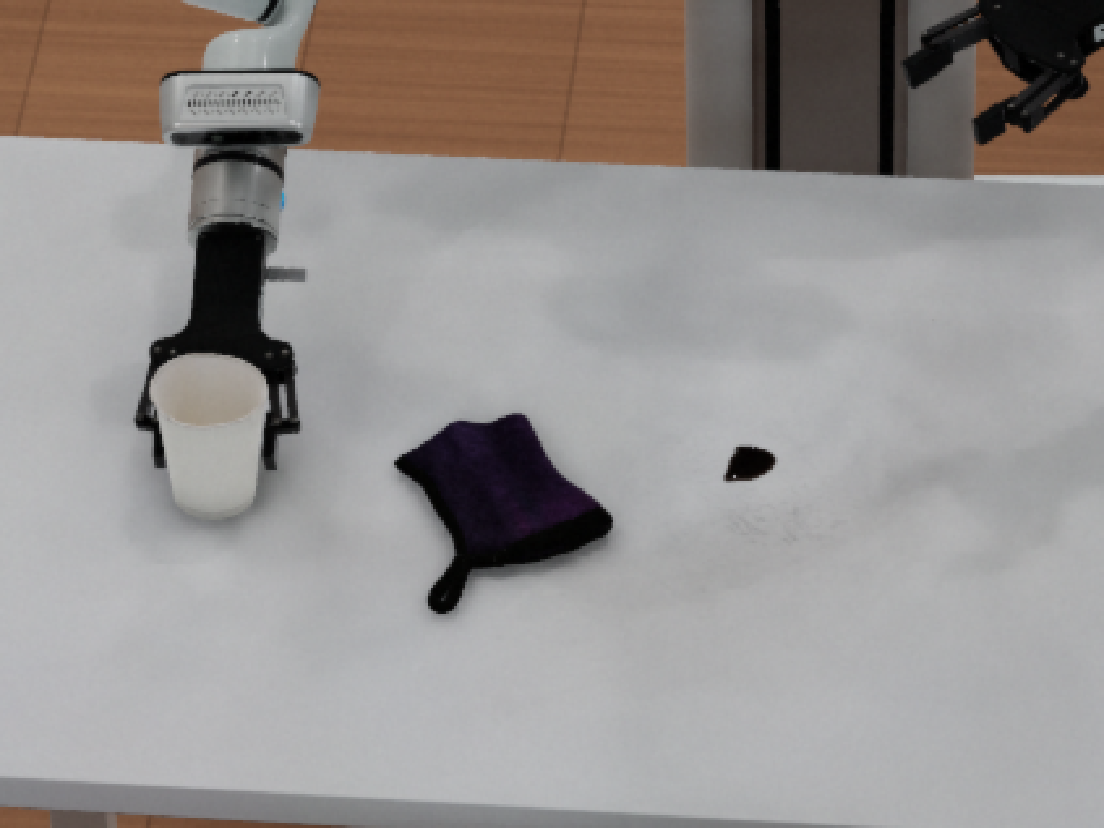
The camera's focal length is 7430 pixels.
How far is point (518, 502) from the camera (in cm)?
451.1
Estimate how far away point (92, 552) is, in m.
4.527
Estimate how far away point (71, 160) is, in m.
4.813
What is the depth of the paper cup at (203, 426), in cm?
454.1
